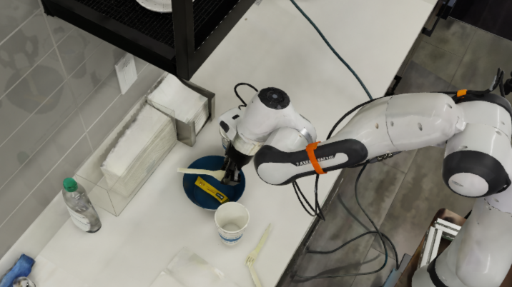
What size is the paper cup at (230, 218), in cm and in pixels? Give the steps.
Actual span ≈ 9.0 cm
Endpoints: (214, 218), (249, 218)
Apparent span = 249 − 214 = 35 px
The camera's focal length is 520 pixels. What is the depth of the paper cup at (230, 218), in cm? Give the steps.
Distance = focal length × actual span ÷ apparent span = 520 × 9.0 ÷ 35 = 133.7 cm
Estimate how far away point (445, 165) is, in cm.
95.2
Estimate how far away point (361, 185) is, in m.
2.557
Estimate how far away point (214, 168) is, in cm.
153.1
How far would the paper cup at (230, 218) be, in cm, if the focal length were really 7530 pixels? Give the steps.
Distance = focal length × actual span ÷ apparent span = 7530 × 9.0 ÷ 35 = 1936.3 cm
